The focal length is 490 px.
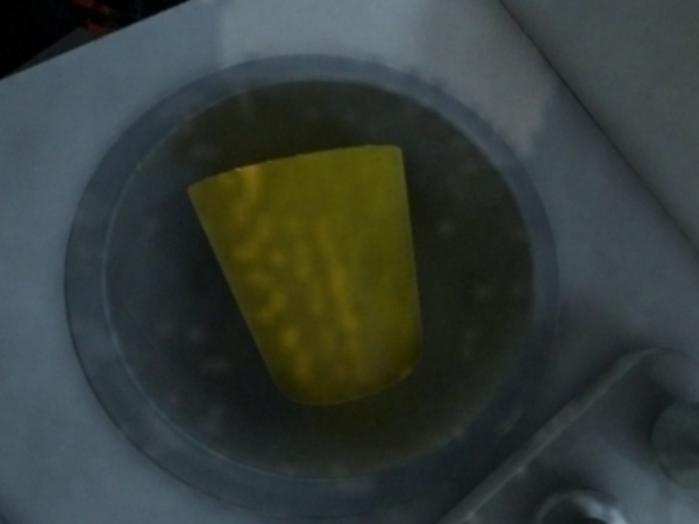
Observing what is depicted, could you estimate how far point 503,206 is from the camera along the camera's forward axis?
0.193m

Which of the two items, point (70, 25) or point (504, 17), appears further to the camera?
point (70, 25)

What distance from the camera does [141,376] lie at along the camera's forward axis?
16.9 cm

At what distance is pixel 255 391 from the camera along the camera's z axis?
0.208 metres

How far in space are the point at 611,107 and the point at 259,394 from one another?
18.3 cm

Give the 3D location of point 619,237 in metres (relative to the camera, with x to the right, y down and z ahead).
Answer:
(0.111, -0.010, 0.183)

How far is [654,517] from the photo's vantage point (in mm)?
136

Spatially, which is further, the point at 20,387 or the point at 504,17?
the point at 504,17

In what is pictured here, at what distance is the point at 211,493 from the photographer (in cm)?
15.3

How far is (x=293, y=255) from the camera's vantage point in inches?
6.38

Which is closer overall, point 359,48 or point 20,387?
point 20,387

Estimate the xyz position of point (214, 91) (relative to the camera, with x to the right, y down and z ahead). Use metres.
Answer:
(-0.042, -0.058, 0.194)

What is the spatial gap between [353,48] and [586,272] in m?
0.126

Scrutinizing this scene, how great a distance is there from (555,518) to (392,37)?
0.186 metres

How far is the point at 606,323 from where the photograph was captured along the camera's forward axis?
0.565 ft

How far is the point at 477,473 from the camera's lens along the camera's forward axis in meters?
0.156

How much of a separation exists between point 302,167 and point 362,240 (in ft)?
0.094
